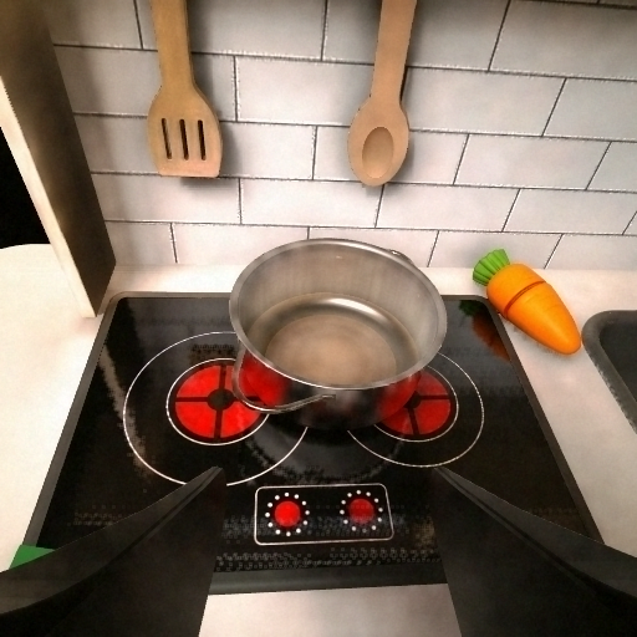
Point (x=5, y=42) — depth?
I'd say 21.4 cm.
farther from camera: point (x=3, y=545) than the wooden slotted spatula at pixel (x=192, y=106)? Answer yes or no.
no
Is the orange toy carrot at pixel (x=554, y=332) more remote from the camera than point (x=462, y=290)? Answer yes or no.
no
